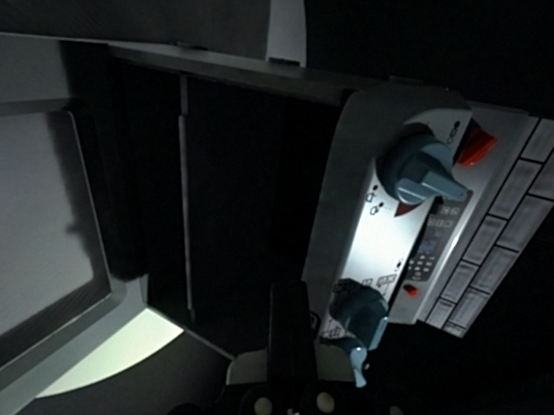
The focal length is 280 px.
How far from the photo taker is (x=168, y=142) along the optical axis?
1.226 ft

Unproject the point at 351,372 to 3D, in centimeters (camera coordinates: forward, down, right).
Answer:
(8.4, 4.9, 2.2)

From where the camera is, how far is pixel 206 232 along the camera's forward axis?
14.54 inches

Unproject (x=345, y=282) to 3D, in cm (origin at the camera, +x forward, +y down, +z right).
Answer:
(20.3, 5.4, 5.0)

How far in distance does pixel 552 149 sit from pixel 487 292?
0.216 meters

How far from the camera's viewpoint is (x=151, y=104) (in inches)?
13.06

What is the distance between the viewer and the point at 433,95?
20.7 centimetres

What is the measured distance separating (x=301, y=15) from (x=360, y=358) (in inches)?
29.86

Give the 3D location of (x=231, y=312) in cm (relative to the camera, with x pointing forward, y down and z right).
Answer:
(45.0, 16.8, -7.3)

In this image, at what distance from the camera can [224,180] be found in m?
0.368

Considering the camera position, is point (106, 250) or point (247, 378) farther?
point (106, 250)

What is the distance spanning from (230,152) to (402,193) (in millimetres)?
247

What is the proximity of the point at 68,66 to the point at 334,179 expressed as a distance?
0.846 ft

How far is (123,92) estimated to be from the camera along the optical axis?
0.986ft

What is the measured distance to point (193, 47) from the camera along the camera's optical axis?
36.3 cm

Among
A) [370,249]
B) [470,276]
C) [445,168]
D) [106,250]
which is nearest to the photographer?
[445,168]

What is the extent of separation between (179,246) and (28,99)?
285 mm

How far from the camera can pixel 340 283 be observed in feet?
0.661

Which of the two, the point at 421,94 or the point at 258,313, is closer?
the point at 421,94

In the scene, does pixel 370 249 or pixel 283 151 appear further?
pixel 283 151

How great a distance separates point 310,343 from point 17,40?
298 mm

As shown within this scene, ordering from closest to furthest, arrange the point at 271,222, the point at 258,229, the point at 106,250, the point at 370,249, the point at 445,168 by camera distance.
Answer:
the point at 445,168 < the point at 370,249 < the point at 106,250 < the point at 258,229 < the point at 271,222

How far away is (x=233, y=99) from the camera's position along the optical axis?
1.078ft
